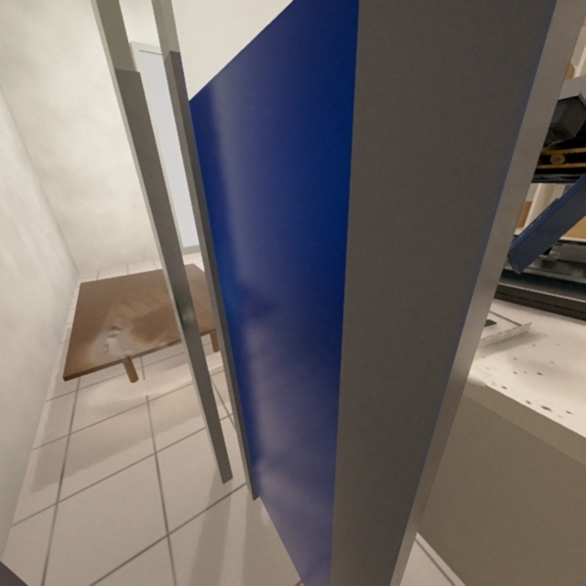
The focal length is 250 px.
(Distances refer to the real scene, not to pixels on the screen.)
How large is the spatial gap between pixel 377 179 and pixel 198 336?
0.585 m

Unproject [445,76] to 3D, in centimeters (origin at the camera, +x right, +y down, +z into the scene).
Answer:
(6.0, -8.5, 10.0)

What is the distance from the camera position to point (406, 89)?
0.113m

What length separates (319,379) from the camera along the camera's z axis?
27.7 cm

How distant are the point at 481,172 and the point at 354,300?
0.324 feet

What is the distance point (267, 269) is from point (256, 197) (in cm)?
8.3

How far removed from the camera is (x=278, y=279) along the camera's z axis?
29.3cm

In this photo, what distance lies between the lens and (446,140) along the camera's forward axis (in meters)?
0.106

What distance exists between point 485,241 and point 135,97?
551 millimetres

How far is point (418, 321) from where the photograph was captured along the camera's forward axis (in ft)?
0.458

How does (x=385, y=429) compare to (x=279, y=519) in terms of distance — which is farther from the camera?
(x=279, y=519)

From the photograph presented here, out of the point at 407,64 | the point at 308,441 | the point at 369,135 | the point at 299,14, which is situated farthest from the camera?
the point at 308,441

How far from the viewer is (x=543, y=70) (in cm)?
8.3

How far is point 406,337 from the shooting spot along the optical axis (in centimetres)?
14.9

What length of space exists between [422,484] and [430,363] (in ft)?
0.350

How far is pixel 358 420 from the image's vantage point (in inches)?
8.35

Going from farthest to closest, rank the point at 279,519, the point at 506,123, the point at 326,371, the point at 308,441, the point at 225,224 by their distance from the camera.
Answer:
the point at 279,519, the point at 225,224, the point at 308,441, the point at 326,371, the point at 506,123

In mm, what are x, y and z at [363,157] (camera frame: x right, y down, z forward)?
(39, -75, 141)

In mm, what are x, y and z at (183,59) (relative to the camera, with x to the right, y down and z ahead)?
(-151, -322, 351)

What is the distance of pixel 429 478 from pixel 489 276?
0.524 ft

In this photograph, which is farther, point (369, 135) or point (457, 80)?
point (369, 135)

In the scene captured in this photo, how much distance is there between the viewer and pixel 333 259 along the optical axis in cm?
20.5

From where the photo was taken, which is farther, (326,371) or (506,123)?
(326,371)
